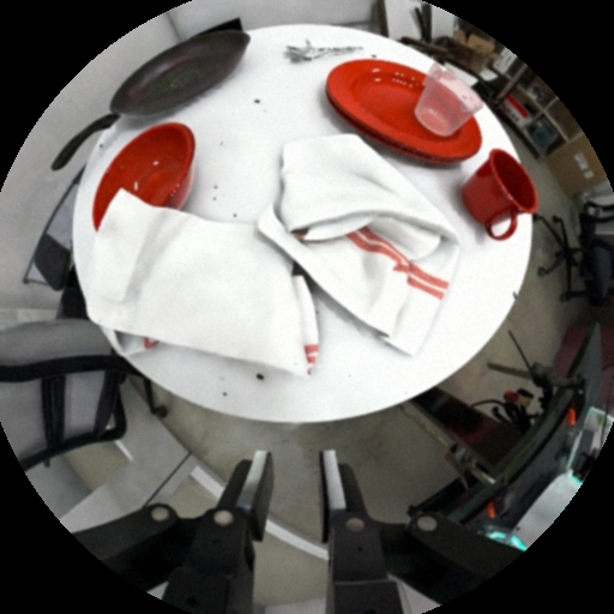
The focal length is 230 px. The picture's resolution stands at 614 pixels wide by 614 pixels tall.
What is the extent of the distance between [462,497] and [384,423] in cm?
85.6

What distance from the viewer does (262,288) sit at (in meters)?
0.206

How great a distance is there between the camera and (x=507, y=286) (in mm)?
232

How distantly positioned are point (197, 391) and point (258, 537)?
0.218m

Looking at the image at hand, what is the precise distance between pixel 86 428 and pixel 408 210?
94.9 cm

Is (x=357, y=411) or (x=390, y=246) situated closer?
(x=390, y=246)

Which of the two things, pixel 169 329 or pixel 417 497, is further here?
pixel 417 497

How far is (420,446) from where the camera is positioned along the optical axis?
0.945 meters

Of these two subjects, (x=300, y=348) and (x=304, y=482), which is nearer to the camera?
(x=300, y=348)

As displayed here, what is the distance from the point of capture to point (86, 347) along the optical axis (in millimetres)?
349

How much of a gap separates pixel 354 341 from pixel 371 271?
7.5 centimetres

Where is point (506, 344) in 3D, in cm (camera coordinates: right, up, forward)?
(118.2, -22.4, 95.4)

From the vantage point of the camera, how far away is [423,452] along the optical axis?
94.4 cm

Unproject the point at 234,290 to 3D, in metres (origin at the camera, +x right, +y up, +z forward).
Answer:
(-0.071, 0.016, 0.212)

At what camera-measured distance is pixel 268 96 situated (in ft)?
0.803

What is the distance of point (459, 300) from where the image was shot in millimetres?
232

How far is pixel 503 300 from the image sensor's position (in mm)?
231

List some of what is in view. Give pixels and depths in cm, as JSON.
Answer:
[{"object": "red mug", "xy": [491, 187], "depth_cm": 17.3}, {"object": "clear plastic measuring cup", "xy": [444, 118], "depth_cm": 18.5}, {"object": "black frying pan", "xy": [150, 104], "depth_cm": 19.8}, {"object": "red plate", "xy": [387, 104], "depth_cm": 22.8}]
